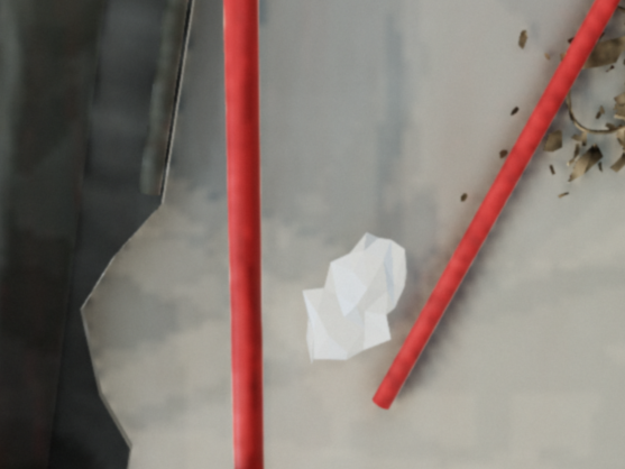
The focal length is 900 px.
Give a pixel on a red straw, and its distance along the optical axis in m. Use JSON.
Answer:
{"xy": [253, 440], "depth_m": 0.151}

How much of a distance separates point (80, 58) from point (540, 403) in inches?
5.74

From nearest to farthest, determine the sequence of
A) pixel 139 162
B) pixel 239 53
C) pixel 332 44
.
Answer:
pixel 239 53 → pixel 139 162 → pixel 332 44

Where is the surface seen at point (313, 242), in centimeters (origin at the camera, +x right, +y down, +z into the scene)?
(0.0, 0.2, 23.7)

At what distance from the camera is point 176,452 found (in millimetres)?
251

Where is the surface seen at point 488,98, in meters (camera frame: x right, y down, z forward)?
(0.044, -0.034, 0.227)

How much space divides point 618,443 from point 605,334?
31mm

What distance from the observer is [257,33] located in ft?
0.455

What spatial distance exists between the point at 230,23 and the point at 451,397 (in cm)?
13.9

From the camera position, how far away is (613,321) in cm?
23.5

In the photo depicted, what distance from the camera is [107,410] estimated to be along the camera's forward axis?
212mm

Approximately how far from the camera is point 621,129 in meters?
0.223

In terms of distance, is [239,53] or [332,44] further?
[332,44]

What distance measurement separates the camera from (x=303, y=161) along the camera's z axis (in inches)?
9.20

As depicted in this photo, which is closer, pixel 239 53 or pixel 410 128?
pixel 239 53

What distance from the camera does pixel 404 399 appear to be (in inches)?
9.59

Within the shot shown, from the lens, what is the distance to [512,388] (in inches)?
9.48

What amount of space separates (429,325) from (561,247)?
0.040 metres
